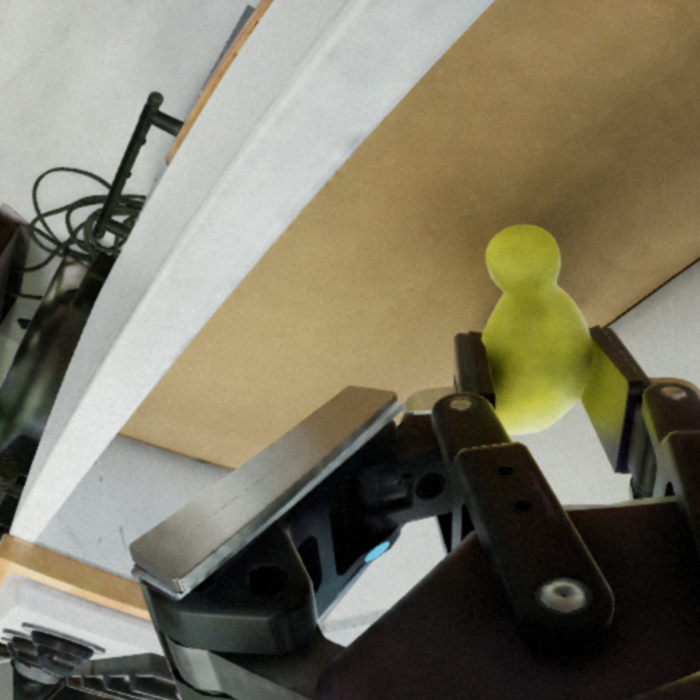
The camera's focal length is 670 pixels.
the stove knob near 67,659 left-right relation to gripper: left
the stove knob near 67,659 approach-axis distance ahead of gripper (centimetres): 5.0
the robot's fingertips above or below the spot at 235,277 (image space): below
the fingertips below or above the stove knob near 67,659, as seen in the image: above
